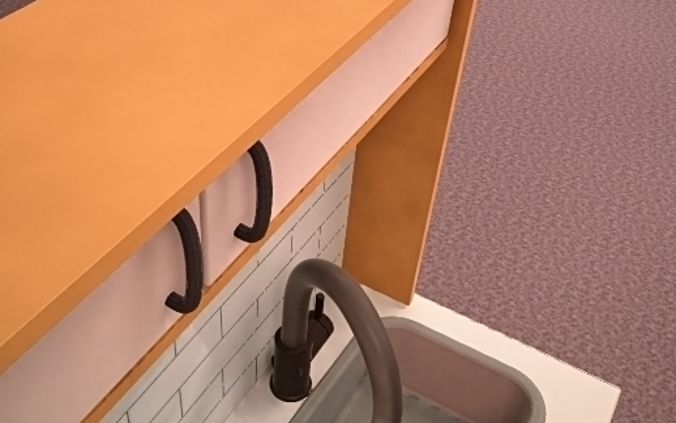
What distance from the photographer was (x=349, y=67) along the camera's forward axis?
43.2 centimetres

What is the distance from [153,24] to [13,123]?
0.073 metres

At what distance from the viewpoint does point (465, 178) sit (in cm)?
194.3

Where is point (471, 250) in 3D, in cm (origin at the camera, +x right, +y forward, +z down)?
(29.4, 176.0, 8.5)

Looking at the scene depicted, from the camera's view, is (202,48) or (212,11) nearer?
(202,48)

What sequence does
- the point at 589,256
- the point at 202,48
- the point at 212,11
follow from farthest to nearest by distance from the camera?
the point at 589,256
the point at 212,11
the point at 202,48

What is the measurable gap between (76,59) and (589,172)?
6.126 ft

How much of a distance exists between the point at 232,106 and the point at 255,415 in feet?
1.515

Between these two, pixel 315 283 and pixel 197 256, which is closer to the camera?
pixel 197 256

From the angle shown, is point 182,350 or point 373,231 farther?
point 373,231

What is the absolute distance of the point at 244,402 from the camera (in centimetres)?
67.9

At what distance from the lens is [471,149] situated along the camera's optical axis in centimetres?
203.0

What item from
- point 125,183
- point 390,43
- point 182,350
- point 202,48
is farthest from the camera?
point 182,350

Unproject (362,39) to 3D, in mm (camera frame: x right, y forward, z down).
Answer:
(9, 309, -67)

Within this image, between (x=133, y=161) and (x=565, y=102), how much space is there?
6.974ft

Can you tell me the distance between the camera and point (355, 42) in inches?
11.95

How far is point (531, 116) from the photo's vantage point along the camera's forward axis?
2.159 meters

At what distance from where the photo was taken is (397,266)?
0.751m

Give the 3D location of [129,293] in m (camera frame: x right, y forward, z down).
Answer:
(-0.084, 0.317, 0.033)

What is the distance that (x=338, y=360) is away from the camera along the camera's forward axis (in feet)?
2.340

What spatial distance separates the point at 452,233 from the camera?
70.67 inches

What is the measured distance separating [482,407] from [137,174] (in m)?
0.582

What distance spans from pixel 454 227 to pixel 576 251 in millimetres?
271
